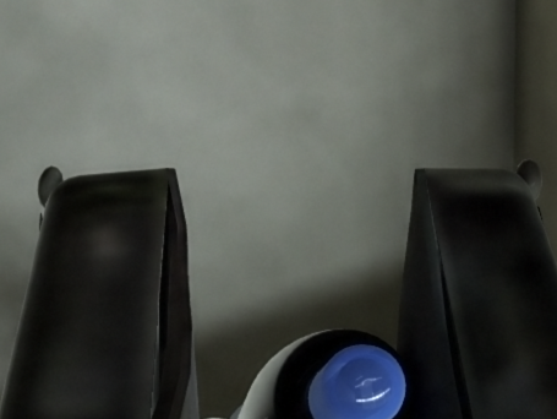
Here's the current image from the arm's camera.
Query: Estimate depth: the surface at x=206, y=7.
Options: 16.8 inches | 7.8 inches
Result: 7.8 inches
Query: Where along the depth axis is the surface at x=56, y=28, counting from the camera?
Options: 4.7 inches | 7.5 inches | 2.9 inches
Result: 7.5 inches
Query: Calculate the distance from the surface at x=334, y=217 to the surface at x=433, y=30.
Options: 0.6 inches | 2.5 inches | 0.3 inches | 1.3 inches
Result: 1.3 inches
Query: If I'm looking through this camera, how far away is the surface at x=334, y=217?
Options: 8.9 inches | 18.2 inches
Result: 8.9 inches
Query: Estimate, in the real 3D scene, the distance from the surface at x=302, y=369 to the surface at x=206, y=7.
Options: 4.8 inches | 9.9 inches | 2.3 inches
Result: 4.8 inches
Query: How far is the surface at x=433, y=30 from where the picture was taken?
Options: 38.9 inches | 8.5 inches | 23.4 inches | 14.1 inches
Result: 8.5 inches
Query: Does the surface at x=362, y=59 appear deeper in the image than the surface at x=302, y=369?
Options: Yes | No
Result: Yes
